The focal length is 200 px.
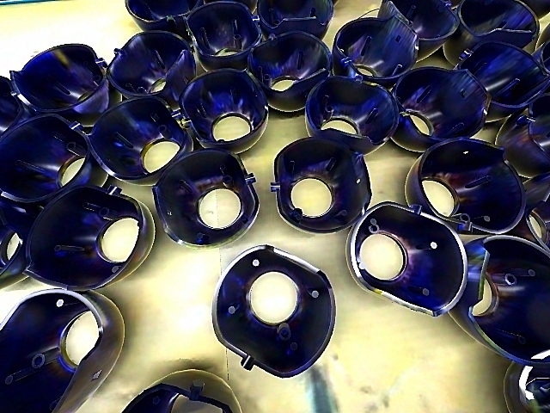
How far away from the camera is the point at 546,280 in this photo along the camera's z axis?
121mm

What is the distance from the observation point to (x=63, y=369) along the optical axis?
124mm

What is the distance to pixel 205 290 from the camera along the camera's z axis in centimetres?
14.0

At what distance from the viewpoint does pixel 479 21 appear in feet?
0.639

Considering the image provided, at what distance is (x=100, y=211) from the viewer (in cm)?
14.2

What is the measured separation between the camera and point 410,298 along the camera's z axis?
125 mm

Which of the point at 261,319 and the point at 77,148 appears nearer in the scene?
the point at 261,319

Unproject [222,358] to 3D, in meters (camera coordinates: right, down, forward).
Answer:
(-0.034, 0.098, 0.129)

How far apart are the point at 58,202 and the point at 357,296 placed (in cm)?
20.5

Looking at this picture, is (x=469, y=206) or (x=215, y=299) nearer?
(x=215, y=299)

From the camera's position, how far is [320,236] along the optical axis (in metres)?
0.151

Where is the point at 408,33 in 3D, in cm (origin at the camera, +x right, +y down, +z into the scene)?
(10.6, -13.7, 15.9)

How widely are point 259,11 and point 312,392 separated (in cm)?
28.9

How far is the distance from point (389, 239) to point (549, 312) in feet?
0.291

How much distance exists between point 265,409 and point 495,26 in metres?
0.375

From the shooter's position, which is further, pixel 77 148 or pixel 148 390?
pixel 77 148

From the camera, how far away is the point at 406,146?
157 mm
